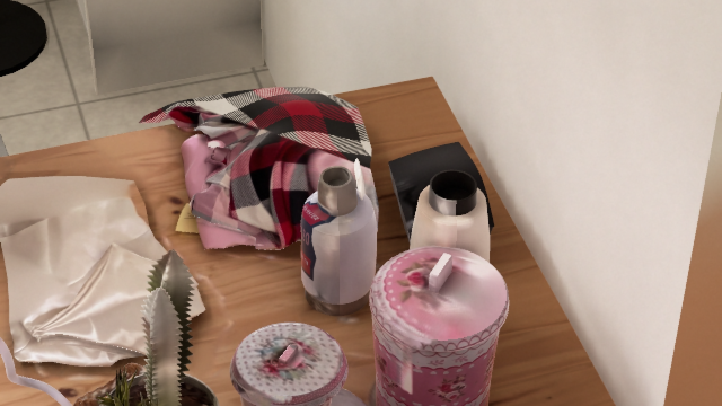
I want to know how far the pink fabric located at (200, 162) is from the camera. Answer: 2.16 m
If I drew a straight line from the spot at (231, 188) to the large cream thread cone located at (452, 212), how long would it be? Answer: 0.36 m
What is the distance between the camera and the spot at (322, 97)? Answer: 2.23 m
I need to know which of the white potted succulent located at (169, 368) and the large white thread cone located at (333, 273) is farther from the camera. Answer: The large white thread cone
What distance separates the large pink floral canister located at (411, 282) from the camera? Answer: 1.79 m
